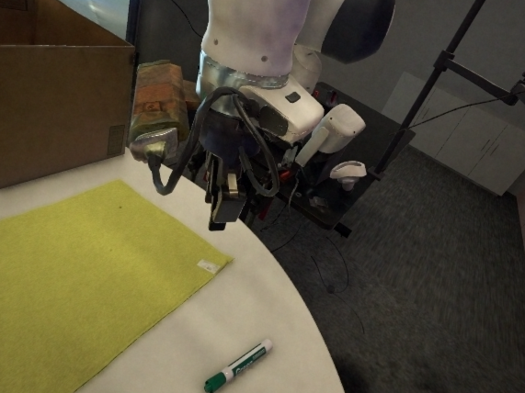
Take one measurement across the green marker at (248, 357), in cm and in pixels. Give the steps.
Actual size ≈ 8.9 cm
Edges: (225, 375), (271, 341)
Apparent size = √((271 − 225)² + (375 − 341)²) = 57 px
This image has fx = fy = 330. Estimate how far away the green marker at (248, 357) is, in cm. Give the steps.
Distance from the camera = focal length × actual size / apparent size = 330 × 8.9 / 57 = 51.5 cm
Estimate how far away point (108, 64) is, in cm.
64.9
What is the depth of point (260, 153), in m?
0.953
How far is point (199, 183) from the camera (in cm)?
199.7
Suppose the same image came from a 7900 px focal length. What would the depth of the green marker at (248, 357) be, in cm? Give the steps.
Distance from the camera = focal length × actual size / apparent size = 7900 × 8.9 / 57 = 1233.5 cm
